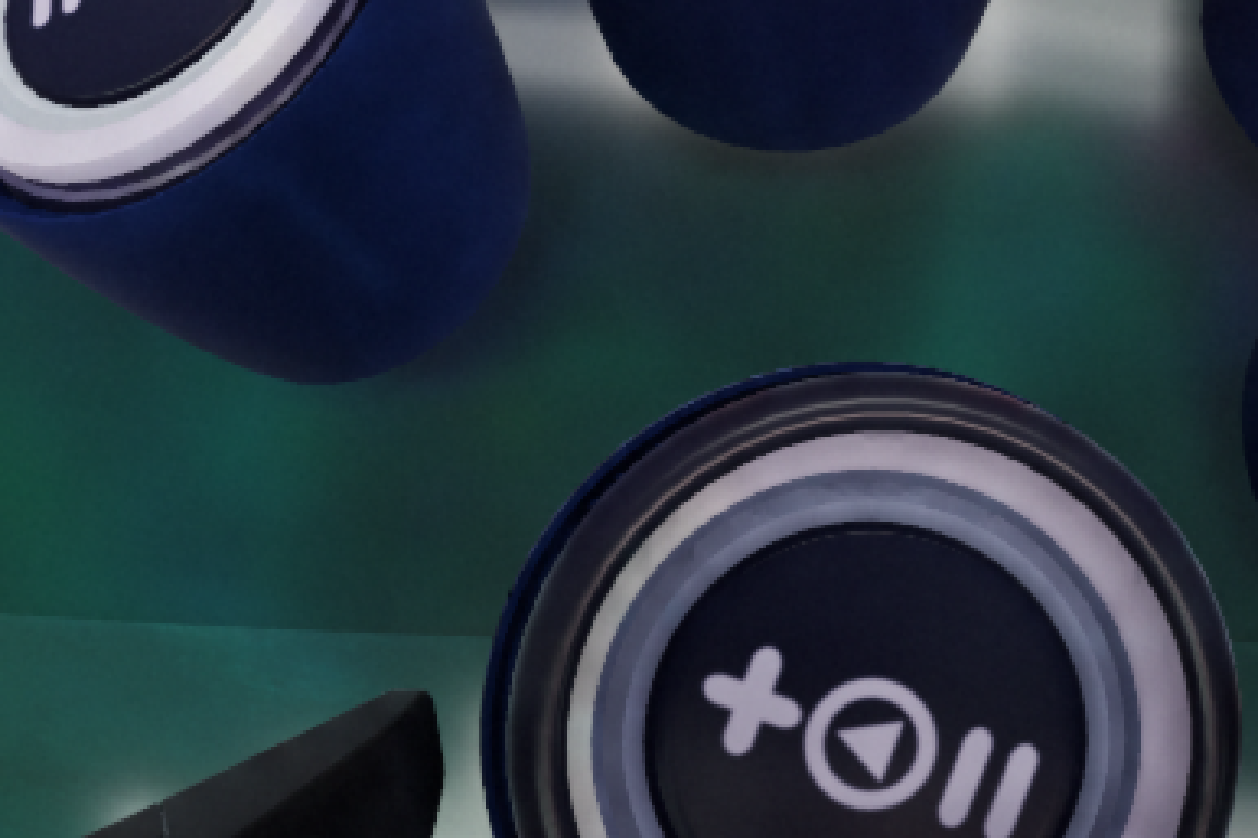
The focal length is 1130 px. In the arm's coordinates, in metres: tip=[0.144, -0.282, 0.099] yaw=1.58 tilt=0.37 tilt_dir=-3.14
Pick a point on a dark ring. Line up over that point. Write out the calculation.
Dark ring: pixel (1008, 422)
Going straight down, the gripper lands at: (860, 724)
Offset right in the picture ≈ 0.016 m
Offset up in the picture ≈ 0.031 m
Picture right, in the arm's axes = (cos(yaw), sin(yaw)) = (cos(1.58), sin(1.58)) = (-0.009, 1.000)
Picture up, in the arm's axes = (-sin(yaw), cos(yaw)) = (-1.000, -0.009)
Move = offset right · picture right + offset up · picture up = 0.016 · (-0.009, 1.000) + 0.031 · (-1.000, -0.009) = (-0.031, 0.016) m
Target = tip + move = (0.144, -0.282) + (-0.031, 0.016) = (0.113, -0.266) m
Distance to move = √((-0.031)² + 0.016²) = 0.035 m
Lined up already (within 0.02 m)? 0.035 ≥ 0.02, so no
